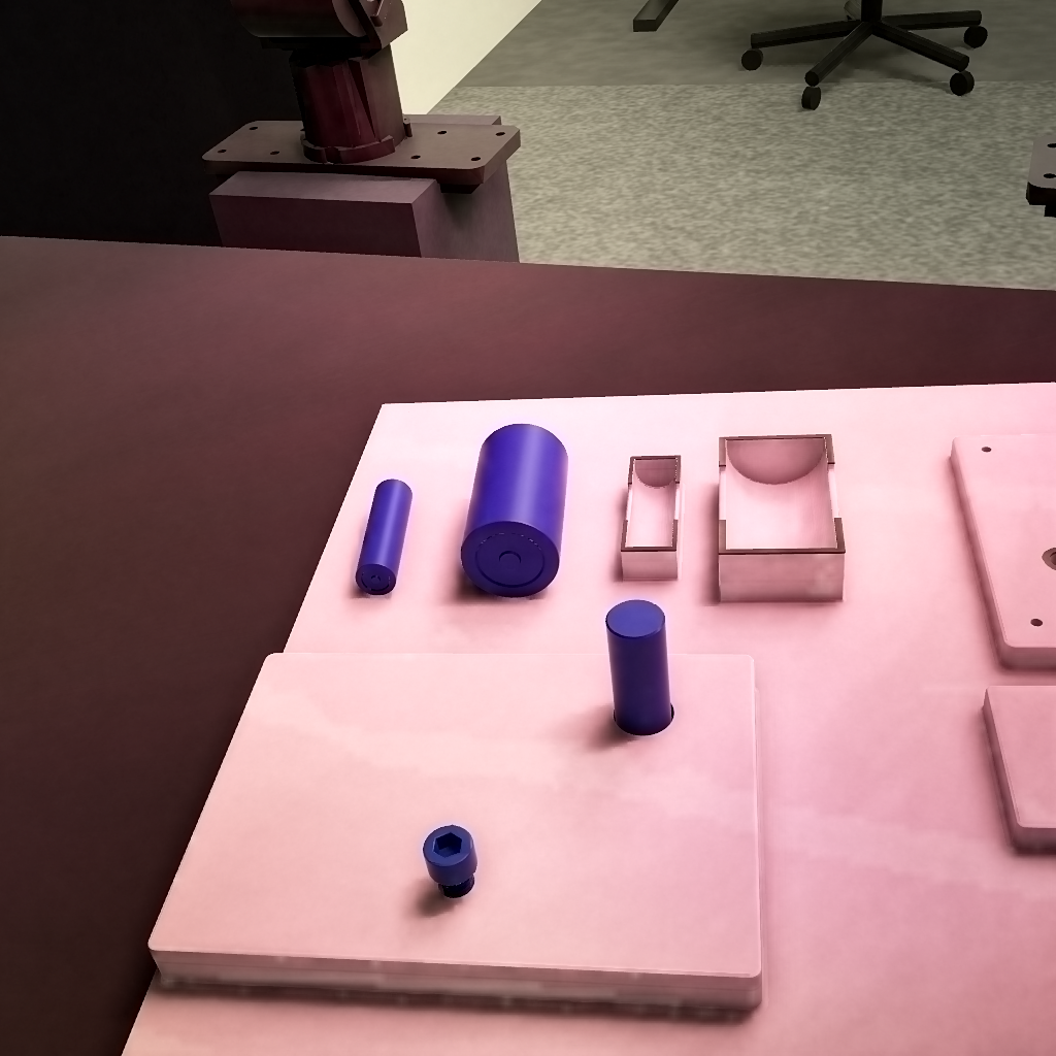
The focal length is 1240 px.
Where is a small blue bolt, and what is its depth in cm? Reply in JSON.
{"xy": [443, 851], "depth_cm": 30.5}
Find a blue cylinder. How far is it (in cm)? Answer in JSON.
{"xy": [635, 640], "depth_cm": 32.1}
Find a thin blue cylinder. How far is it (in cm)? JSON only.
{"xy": [392, 516], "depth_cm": 43.7}
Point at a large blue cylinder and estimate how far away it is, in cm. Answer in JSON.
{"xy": [497, 517], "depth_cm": 39.7}
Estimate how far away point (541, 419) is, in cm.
50.1
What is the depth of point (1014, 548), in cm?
39.2
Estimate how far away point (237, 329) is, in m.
0.61
